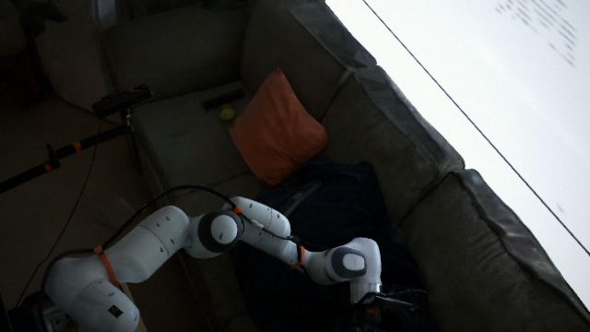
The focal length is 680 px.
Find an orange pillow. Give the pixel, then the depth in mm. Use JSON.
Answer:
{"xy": [273, 127], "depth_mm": 2496}

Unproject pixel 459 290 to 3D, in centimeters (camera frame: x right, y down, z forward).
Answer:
(47.3, 35.9, 195.9)

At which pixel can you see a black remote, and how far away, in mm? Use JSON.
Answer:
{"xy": [234, 95], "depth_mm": 2841}

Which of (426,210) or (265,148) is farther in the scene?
(265,148)

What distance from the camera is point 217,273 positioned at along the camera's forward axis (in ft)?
7.758

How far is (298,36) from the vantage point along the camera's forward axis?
2.606 meters

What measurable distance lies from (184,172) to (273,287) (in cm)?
67.5

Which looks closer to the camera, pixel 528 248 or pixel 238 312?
pixel 528 248

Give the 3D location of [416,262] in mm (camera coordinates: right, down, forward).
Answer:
(374, 297, 2104)

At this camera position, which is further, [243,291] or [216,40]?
[216,40]

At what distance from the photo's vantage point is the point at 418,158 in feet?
7.080

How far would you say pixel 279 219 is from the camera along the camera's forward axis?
1.769m

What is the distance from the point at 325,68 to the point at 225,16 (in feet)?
2.035

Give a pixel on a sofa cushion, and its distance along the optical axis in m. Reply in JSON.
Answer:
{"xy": [353, 121], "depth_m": 2.367}

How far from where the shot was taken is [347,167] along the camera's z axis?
7.459 ft

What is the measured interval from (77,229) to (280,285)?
1.248 m

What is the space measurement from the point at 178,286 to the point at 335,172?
95.4 centimetres

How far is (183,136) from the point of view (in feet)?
8.928

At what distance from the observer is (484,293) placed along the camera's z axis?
190.5 centimetres

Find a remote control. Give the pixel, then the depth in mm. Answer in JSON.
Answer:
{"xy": [289, 208], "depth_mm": 2199}

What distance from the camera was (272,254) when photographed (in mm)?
1828
